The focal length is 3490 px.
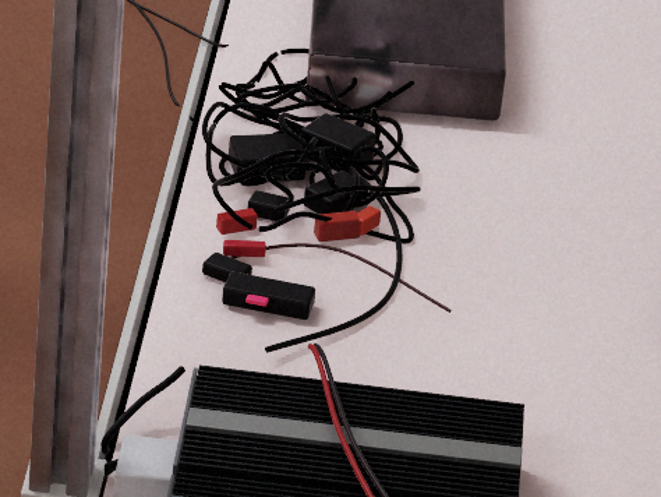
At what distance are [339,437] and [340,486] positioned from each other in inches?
1.67

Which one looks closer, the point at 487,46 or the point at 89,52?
the point at 89,52

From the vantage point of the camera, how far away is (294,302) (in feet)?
8.424

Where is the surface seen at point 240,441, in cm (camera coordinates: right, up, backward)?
(-6.1, -13.0, -235.0)

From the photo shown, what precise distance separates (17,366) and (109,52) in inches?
15.24

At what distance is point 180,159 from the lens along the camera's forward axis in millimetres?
2778

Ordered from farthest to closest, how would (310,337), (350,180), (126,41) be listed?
(126,41), (350,180), (310,337)

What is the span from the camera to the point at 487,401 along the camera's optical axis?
2.416m

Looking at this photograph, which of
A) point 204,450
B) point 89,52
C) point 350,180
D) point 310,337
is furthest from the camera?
point 350,180

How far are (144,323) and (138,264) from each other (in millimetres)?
45

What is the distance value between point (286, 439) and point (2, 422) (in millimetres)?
212

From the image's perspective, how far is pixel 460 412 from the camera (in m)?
2.401

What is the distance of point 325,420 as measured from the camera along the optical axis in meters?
2.383

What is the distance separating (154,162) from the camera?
107.88 inches

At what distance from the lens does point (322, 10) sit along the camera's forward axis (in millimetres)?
2876

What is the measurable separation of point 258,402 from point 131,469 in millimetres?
103

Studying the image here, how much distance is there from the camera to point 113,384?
2483mm

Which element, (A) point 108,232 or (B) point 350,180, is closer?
(A) point 108,232

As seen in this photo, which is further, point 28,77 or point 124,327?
point 28,77

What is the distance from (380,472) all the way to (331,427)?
0.054 m

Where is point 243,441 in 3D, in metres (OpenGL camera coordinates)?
(-0.059, -0.130, -2.350)

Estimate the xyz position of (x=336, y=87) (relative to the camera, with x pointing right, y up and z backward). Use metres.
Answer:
(0.005, 0.131, -2.830)

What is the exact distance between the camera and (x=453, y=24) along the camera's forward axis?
2.875 meters
